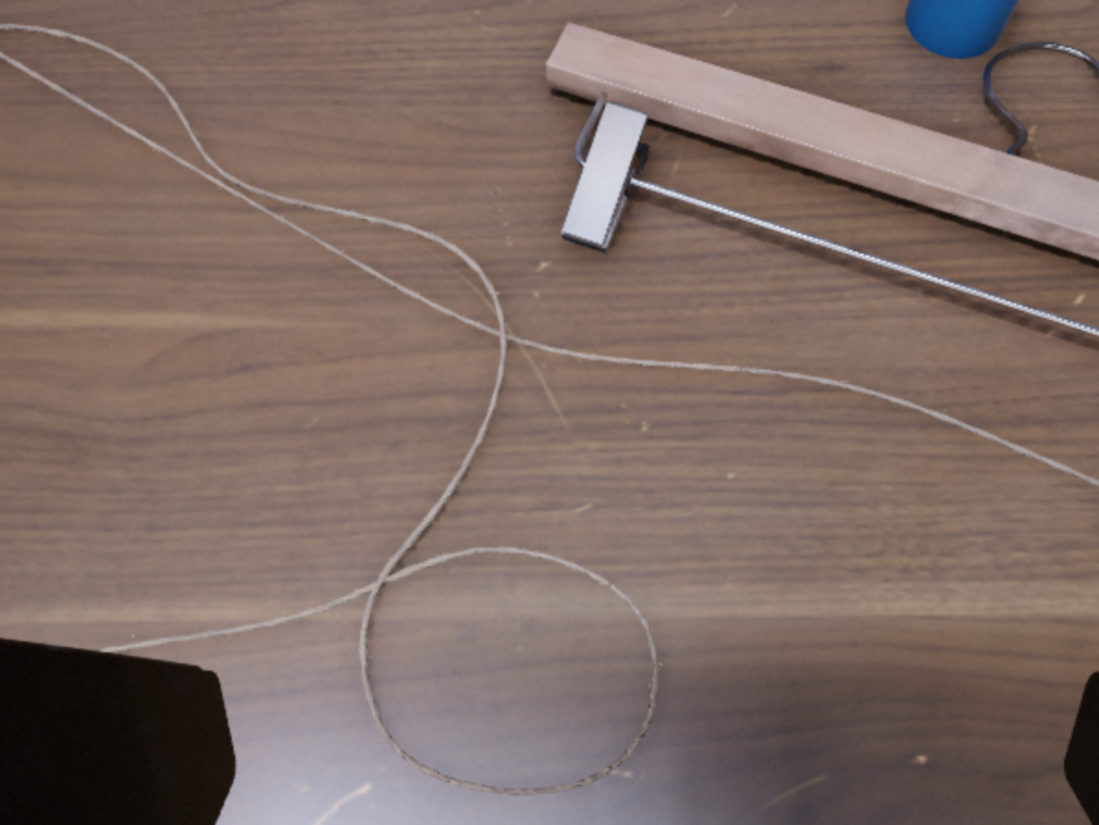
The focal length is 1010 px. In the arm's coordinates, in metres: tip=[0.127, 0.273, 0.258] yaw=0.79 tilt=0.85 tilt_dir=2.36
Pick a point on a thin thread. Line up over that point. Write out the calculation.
Thin thread: pixel (421, 768)
Where the gripper would land: (600, 812)
Offset right in the picture: about -0.054 m
Offset up in the picture: about 0.012 m
Picture right, in the arm's axes = (cos(yaw), sin(yaw)) = (cos(0.79), sin(0.79)) = (0.704, 0.710)
Picture up, in the arm's axes = (-sin(yaw), cos(yaw)) = (-0.710, 0.704)
Move = offset right * picture right + offset up * picture up = -0.054 * (0.704, 0.710) + 0.012 * (-0.710, 0.704) = (-0.047, -0.030) m
Target = tip + move = (0.127, 0.273) + (-0.047, -0.030) = (0.080, 0.243) m
Distance to move = sqrt((-0.047)^2 + (-0.030)^2) = 0.056 m
Lined up before moving (within 0.02 m)? 0.056 >= 0.02, so no
